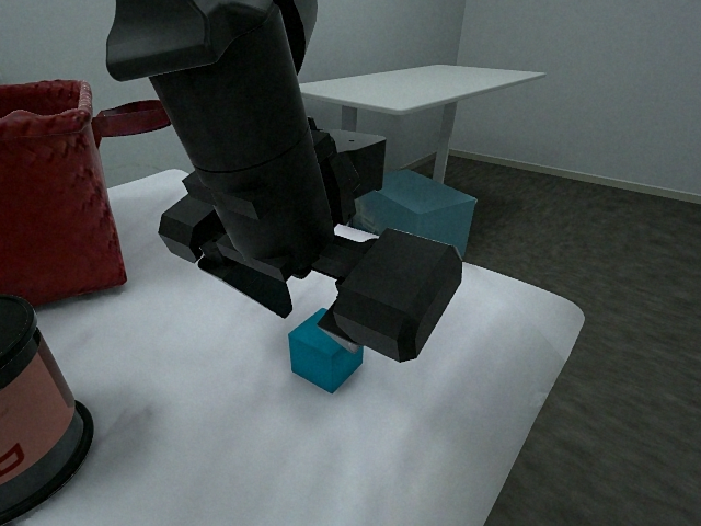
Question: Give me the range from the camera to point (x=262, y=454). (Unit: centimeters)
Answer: 25.5cm

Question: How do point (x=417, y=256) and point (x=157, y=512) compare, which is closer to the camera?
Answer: point (x=417, y=256)

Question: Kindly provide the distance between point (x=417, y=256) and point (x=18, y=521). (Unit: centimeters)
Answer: 26.7cm

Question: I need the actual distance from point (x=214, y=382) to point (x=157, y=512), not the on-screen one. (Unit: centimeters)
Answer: 9.6cm

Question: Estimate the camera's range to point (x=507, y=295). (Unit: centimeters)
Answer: 41.8cm

